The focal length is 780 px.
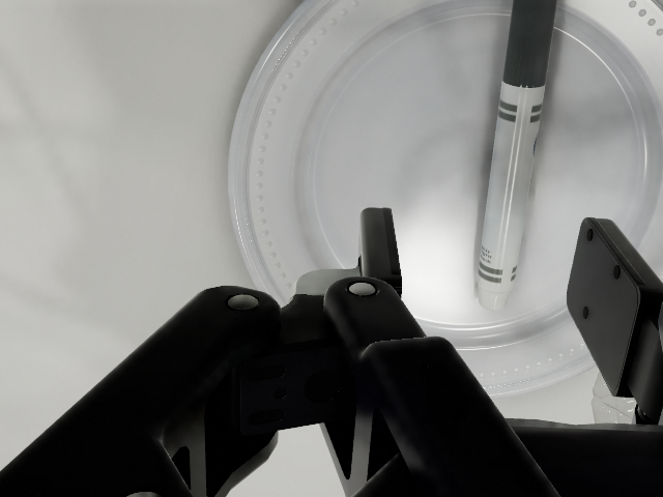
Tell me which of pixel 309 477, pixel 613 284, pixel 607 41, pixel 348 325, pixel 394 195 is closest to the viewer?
pixel 348 325

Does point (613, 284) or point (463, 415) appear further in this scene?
point (613, 284)

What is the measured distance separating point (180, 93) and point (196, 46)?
19mm

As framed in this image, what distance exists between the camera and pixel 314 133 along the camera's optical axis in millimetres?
294

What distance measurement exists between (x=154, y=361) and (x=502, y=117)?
19.9 centimetres

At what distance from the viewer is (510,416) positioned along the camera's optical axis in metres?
0.349

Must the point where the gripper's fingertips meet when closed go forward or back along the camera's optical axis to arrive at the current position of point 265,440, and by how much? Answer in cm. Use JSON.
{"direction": "back", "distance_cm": 4.7}

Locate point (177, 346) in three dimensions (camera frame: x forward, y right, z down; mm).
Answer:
(107, -21, 13)

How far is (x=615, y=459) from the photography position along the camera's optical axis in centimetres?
9.3

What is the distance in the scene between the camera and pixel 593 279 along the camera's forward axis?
157mm

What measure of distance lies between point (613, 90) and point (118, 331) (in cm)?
22.1

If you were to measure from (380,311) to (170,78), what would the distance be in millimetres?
197

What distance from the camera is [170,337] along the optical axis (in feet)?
0.359

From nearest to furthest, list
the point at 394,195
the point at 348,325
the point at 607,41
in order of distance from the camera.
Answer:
1. the point at 348,325
2. the point at 607,41
3. the point at 394,195

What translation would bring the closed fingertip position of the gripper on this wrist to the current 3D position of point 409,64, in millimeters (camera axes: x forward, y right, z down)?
(111, -4, -67)

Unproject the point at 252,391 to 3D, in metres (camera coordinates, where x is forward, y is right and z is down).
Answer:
(0.119, -0.012, 0.022)

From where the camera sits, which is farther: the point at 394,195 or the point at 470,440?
the point at 394,195

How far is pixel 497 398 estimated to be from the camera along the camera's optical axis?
0.331 metres

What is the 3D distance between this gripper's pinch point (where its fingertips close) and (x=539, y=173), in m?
0.140

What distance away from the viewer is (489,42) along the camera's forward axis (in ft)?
0.918

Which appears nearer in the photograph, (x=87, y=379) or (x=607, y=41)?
(x=607, y=41)

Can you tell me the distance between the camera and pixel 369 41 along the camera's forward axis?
0.908 feet

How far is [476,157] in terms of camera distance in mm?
298

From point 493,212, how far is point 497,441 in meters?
0.213

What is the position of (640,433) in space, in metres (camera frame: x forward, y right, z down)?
(0.098, 0.039, 0.023)

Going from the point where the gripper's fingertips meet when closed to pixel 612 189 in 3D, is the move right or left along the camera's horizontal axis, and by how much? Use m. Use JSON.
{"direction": "right", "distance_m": 0.077}

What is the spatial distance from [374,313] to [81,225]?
224mm
